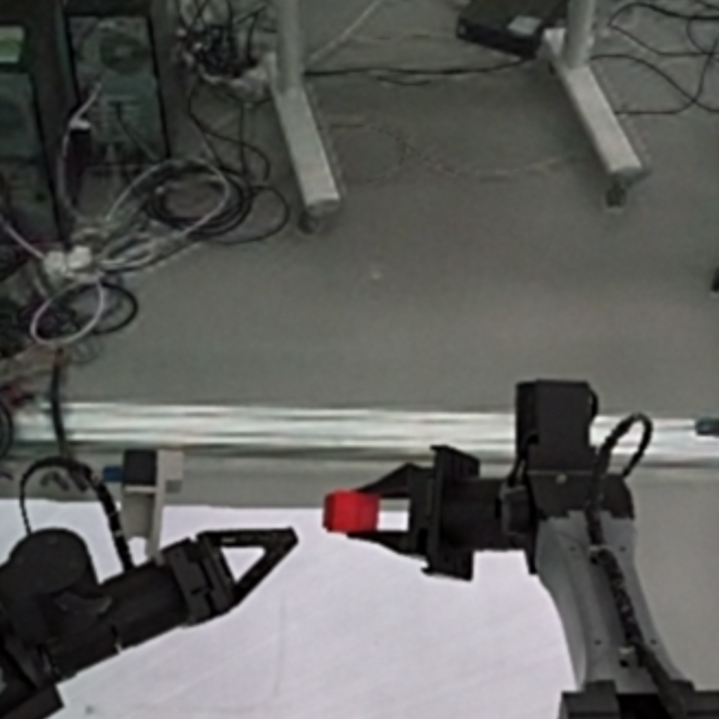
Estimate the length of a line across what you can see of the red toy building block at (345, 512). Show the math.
Physical span ≈ 4.5 cm
Edge pixels: (322, 512), (379, 512)
Span in the image = 379 - 322 = 57 px
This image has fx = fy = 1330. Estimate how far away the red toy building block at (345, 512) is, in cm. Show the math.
Distance from the camera = focal length · physical span / span in the image = 1330 · 4.5 / 57 = 105.0 cm
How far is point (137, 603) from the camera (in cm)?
100.4
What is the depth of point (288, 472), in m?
2.17
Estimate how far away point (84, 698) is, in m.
1.20
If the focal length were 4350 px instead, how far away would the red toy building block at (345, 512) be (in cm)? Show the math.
Distance from the camera = focal length · physical span / span in the image = 4350 · 4.5 / 57 = 343.4 cm
